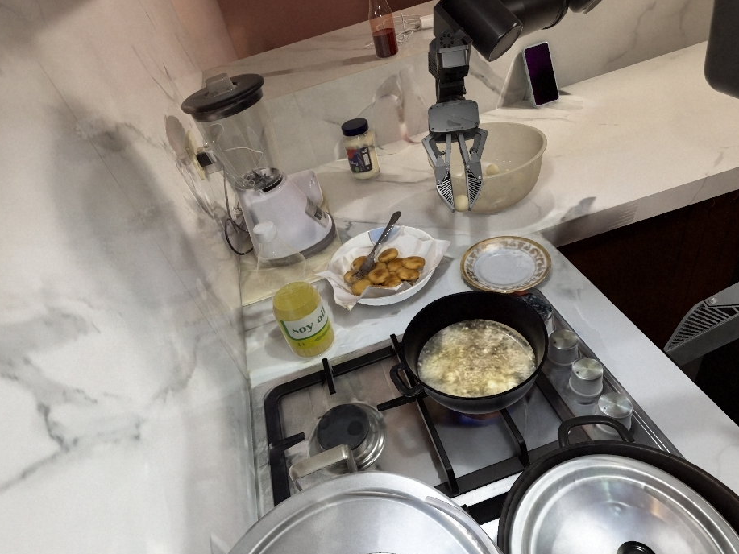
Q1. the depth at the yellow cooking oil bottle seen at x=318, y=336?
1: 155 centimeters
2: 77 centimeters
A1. 2

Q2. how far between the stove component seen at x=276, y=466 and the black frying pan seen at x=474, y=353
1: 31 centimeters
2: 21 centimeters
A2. 1

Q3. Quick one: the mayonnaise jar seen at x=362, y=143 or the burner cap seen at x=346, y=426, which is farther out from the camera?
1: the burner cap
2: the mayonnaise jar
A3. 2

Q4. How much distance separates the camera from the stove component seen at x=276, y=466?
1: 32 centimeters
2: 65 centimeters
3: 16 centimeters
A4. 2

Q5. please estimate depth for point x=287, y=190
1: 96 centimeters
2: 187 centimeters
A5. 1

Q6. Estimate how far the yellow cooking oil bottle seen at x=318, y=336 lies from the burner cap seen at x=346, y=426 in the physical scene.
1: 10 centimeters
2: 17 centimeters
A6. 2

